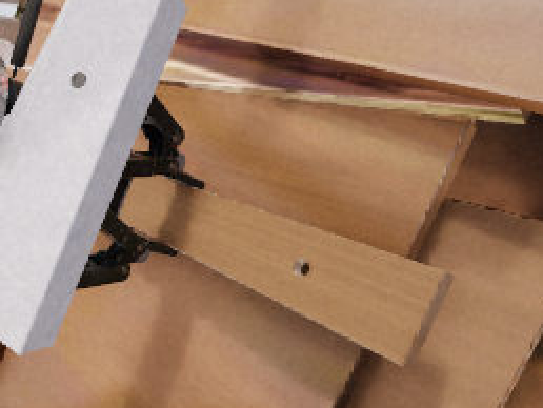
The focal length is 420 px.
1. What's the camera's distance to the spot at (451,38)? Roughly is fine.
0.26 metres
2. Please tell me the depth of the brown wooden plank @ (264,242) as seen from the camera. Roughly is fine.
0.27 metres
3. Report the depth value at the spot at (154,295). Roughly is fine.
0.33 metres
4. Estimate the distance from the camera to the spot at (295,125). Roughly is fine.
0.32 metres
